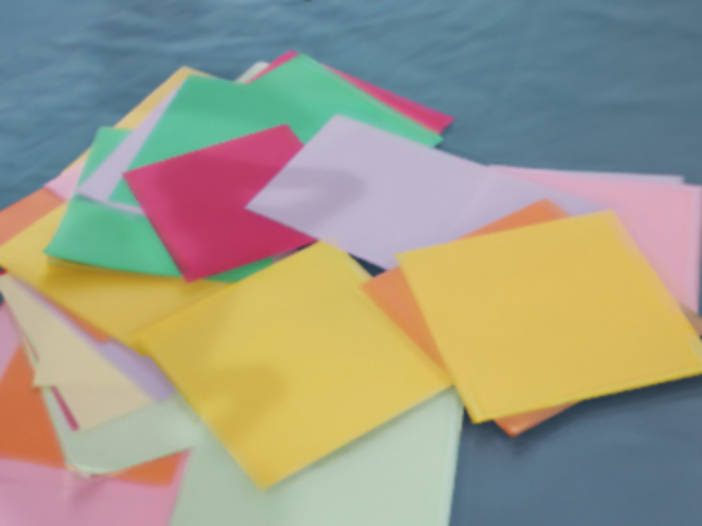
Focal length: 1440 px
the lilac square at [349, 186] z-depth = 22.0 inches.
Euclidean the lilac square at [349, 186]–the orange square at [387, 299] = 2.6 inches.
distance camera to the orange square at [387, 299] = 20.1 inches.
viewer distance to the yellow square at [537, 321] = 19.8 inches.
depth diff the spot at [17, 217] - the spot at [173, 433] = 3.2 inches.
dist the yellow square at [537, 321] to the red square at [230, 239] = 4.7 inches.
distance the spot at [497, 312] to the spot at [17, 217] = 7.5 inches.
